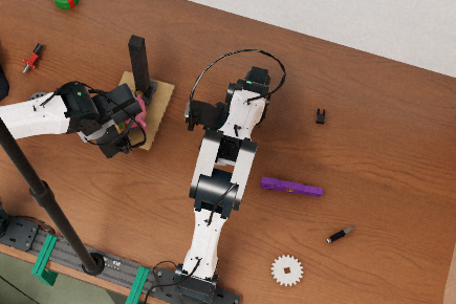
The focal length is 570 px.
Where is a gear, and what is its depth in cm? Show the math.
Pixel: (296, 276)
Opposite edges: (280, 256), (294, 284)
Size in the image = √((294 − 280)² + (284 − 256)²) = 31 px
Actual size ≈ 7.0 cm
Depth = focal length × actual size ÷ size in the image = 570 × 7.0 ÷ 31 = 128.7 cm
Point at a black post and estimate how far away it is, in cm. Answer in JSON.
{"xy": [143, 74], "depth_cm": 137.2}
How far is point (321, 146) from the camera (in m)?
1.429
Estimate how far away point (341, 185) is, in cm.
139.5
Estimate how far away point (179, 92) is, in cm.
148.8
